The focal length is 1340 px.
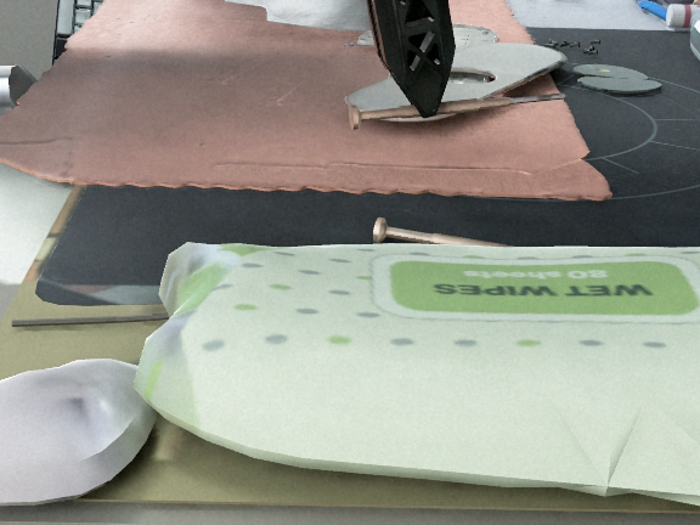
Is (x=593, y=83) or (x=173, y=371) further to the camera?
(x=593, y=83)

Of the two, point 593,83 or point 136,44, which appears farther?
point 136,44

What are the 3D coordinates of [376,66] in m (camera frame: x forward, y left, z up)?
(0.784, -0.015, 0.114)

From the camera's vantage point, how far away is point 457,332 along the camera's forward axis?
367 millimetres

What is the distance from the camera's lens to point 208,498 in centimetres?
35.5

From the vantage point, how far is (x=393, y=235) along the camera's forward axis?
0.522 m

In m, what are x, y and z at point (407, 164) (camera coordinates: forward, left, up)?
(0.615, -0.026, 0.045)

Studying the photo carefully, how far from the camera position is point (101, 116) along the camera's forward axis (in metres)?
0.675

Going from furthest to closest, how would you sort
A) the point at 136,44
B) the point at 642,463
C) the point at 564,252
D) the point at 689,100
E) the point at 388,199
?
the point at 136,44 > the point at 689,100 > the point at 388,199 > the point at 564,252 > the point at 642,463

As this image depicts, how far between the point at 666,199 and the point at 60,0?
1020 millimetres

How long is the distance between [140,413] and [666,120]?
41.2 centimetres

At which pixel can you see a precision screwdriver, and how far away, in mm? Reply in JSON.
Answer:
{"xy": [446, 108], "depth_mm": 556}

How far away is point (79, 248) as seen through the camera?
0.514 metres

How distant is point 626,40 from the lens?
2.852 ft

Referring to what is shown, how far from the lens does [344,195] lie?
579 mm

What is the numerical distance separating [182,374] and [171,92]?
1.245ft

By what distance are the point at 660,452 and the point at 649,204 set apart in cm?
24.8

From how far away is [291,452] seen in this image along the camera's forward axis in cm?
35.4
